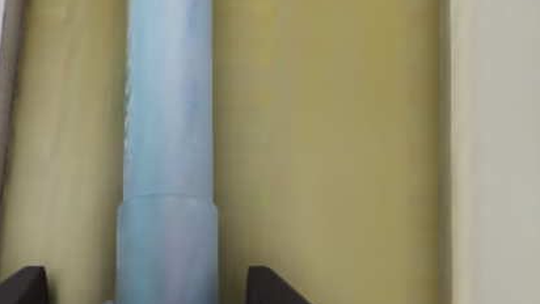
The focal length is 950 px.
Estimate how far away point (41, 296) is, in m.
0.123
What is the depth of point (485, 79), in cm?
13.6
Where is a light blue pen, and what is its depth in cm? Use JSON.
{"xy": [157, 95], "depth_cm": 12.9}
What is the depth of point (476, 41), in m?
0.137
